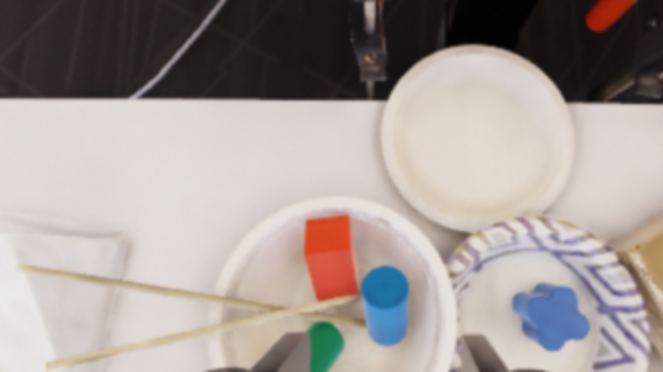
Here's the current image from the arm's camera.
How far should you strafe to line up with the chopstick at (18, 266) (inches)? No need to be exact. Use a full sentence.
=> I need to move sideways to line up with the chopstick at (18, 266), and the move is 7 inches left.
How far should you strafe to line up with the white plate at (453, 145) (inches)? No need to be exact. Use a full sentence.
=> I need to move sideways to line up with the white plate at (453, 145), and the move is 2 inches right.
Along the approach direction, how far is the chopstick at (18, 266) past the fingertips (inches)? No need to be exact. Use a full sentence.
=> The along-axis distance from the fingertips to the chopstick at (18, 266) works out to 5 inches.
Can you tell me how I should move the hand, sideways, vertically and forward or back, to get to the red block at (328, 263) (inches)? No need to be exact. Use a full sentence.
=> For the tool tip to get to the red block at (328, 263), move it 2 inches left, 0 inches up and 7 inches forward.
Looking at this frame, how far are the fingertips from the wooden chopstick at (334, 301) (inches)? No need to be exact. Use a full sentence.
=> The wooden chopstick at (334, 301) lies roughly 8 inches from the fingertips.
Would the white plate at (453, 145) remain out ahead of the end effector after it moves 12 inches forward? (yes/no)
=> No
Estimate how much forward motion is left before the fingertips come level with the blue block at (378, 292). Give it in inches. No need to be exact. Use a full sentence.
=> The along-axis distance from the fingertips to the blue block at (378, 292) works out to 7 inches.
